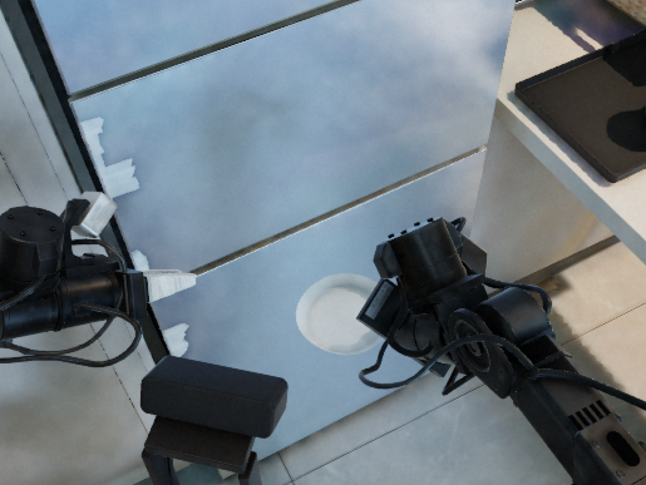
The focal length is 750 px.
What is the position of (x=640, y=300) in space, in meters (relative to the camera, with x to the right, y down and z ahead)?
(0.837, 0.152, 1.992)

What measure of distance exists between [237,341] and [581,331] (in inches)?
40.53

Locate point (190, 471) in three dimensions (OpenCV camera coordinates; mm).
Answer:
(-310, 535, 1749)

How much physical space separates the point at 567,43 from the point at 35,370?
1074 mm

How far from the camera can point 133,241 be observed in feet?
3.30

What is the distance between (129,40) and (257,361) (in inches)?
29.72

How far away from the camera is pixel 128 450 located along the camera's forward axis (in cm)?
157.9

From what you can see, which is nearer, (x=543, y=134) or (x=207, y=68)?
(x=207, y=68)

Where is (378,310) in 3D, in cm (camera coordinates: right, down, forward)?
(5.3, 6.5, 72.6)

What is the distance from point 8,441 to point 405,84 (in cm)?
95.1

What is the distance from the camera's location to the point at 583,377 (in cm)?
51.9

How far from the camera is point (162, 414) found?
1.761ft

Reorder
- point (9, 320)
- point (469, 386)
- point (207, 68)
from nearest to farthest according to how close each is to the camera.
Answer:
point (9, 320) < point (207, 68) < point (469, 386)

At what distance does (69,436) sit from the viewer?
1.44 m

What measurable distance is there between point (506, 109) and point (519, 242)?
2.009ft

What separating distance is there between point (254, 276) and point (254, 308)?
0.294ft

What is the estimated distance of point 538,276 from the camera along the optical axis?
6.590ft

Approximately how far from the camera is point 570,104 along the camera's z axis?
122.3 cm

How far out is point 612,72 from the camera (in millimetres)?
1268

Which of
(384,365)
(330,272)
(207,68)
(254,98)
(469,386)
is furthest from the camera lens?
(469,386)

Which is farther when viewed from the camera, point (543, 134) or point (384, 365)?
point (384, 365)

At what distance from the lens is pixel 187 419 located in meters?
0.53

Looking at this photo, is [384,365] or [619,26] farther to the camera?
[384,365]
